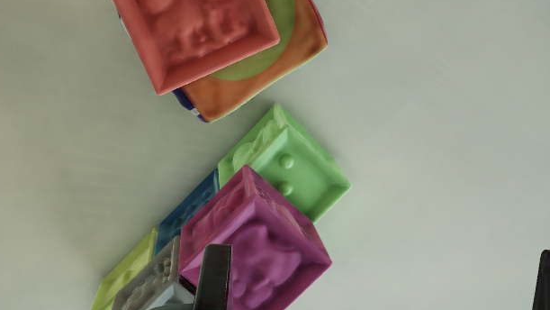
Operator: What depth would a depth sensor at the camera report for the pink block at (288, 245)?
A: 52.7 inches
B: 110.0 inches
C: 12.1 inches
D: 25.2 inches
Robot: C
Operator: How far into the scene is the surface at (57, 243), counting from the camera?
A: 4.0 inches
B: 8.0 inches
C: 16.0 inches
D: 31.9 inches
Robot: C
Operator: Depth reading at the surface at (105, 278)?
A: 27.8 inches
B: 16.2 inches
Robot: B
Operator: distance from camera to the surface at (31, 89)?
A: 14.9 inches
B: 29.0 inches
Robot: A
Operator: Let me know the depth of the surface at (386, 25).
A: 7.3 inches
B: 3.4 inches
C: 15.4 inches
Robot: C
